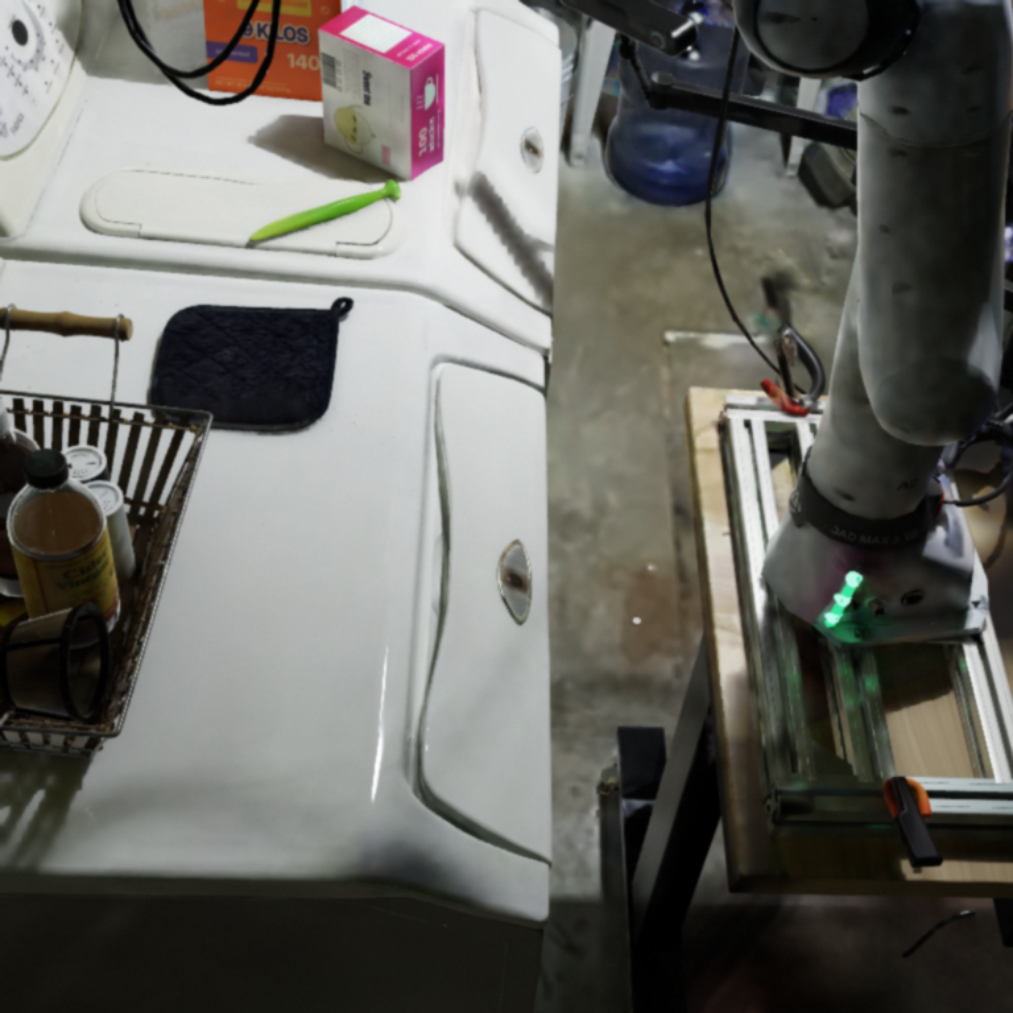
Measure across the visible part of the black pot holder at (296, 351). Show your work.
Actual span ≈ 17.0 cm
Opposite edges: (154, 372), (336, 363)
Apparent span = √((336 - 154)² + (372 - 363)²) = 182 px
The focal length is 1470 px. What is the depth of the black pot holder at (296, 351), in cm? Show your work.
Depth = focal length · actual span / apparent span = 1470 · 17.0 / 182 = 137.3 cm
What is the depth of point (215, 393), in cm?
138.3
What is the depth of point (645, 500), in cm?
263.9
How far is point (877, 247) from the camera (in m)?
1.087
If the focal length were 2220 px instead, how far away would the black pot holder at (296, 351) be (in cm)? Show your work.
Depth = focal length · actual span / apparent span = 2220 · 17.0 / 182 = 207.4 cm
